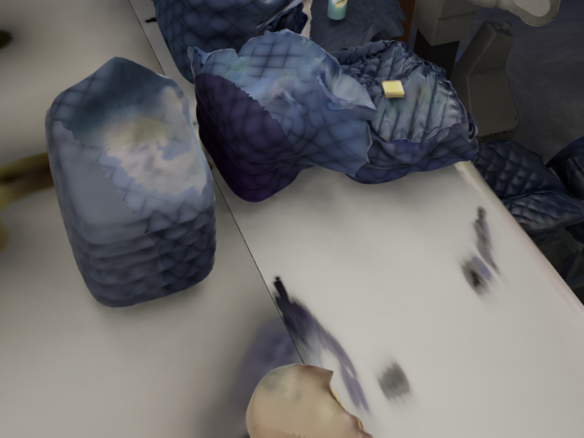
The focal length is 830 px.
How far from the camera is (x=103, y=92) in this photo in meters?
1.97

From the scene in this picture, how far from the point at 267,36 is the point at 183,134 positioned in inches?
17.09

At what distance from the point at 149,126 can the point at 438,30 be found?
135.2 centimetres

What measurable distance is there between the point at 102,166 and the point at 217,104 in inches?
15.39

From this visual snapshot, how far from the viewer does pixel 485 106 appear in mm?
3211

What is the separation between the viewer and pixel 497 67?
3.23 m

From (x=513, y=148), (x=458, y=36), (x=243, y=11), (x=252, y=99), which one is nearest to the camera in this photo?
(x=252, y=99)

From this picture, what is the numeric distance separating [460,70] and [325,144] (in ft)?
4.39

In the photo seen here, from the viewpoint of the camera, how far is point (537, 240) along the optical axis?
2597 mm

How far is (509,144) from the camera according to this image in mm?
2660

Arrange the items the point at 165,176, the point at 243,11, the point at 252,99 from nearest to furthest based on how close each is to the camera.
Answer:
the point at 165,176, the point at 252,99, the point at 243,11

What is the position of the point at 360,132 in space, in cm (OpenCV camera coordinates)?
(16.7, -21.2, 205.3)

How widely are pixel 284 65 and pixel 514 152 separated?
907 mm

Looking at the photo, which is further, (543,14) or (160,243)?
(543,14)

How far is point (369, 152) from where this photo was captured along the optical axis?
7.373 ft

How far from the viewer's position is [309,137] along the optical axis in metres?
2.07

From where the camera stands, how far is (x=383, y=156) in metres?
2.24

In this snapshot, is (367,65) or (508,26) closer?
(367,65)

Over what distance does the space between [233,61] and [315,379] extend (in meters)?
0.89

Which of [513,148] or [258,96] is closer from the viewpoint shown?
[258,96]

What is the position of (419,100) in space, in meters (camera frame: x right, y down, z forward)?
(0.358, -0.333, 2.356)

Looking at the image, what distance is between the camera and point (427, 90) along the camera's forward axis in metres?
2.37

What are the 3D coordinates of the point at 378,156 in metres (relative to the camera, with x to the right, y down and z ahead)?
(0.231, -0.168, 2.236)
